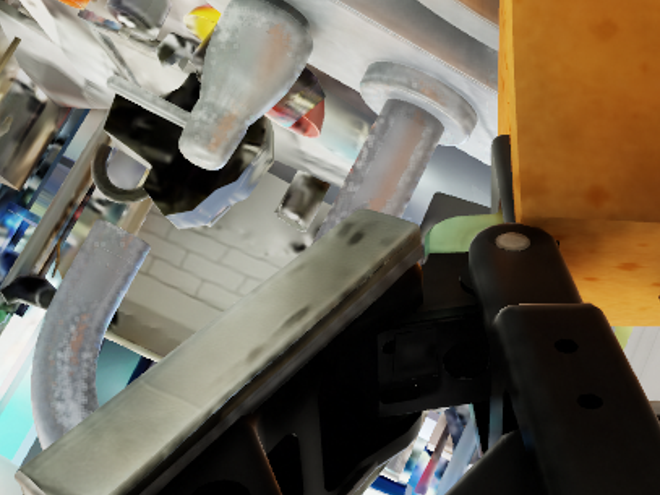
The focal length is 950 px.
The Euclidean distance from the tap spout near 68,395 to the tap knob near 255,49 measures 119 millimeters.
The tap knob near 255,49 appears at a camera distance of 260 millimeters.
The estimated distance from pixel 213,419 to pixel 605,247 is 67 millimeters.
